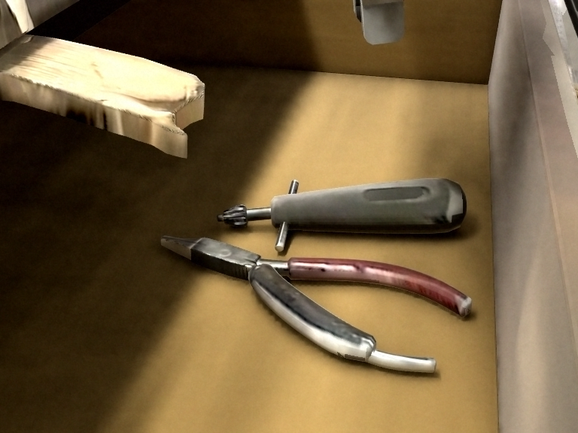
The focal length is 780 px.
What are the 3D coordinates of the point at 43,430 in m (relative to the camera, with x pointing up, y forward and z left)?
(-0.077, 0.280, 0.089)

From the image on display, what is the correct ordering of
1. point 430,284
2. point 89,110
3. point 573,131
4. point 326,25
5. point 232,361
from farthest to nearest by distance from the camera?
point 326,25, point 430,284, point 232,361, point 573,131, point 89,110

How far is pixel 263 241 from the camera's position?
39.5 centimetres

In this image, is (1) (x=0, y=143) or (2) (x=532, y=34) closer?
(2) (x=532, y=34)

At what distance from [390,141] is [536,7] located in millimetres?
119

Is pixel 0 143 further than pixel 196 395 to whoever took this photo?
Yes

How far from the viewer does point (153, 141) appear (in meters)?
0.251

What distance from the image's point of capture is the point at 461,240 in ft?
1.316

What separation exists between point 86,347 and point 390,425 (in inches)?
4.98

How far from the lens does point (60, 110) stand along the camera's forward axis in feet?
0.805

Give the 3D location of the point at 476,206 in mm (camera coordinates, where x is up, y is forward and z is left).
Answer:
(6, 433, -102)

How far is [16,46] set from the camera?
0.259 m

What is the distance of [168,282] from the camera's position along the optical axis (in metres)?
0.362

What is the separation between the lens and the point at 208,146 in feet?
1.606

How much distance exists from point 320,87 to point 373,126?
0.251 feet

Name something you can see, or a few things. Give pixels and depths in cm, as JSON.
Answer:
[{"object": "pliers", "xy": [284, 295], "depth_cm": 33.5}, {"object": "wooden bench pin", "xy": [82, 92], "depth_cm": 24.4}]

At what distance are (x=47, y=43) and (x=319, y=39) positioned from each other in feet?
1.167

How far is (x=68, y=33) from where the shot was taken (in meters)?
0.353
